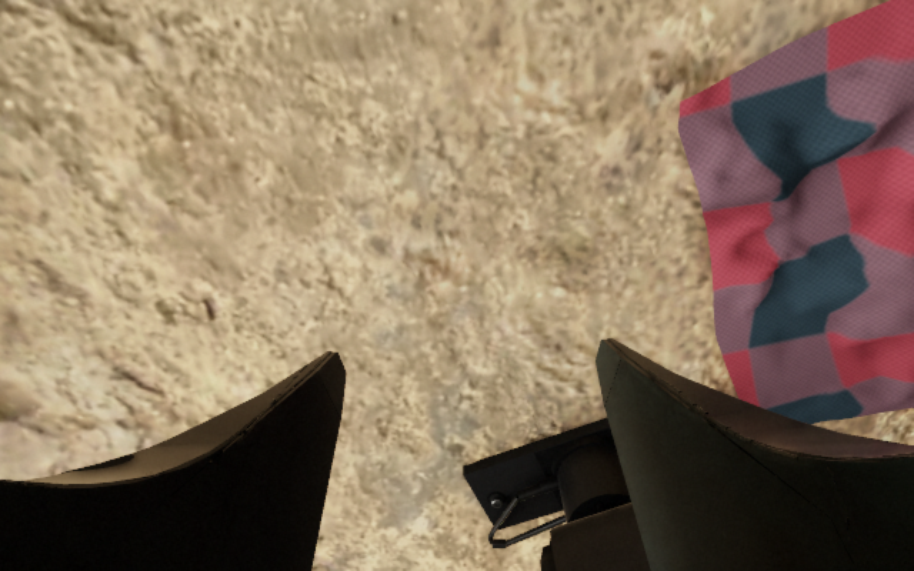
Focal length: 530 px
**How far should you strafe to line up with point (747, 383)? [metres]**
right: 0.230 metres

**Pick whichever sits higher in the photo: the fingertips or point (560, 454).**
the fingertips

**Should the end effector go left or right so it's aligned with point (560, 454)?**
right

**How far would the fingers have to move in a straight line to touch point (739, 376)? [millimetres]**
357 millimetres

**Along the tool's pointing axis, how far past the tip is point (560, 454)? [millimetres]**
100 millimetres

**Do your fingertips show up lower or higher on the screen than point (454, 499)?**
higher

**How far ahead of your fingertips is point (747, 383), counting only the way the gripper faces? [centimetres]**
13.4 centimetres

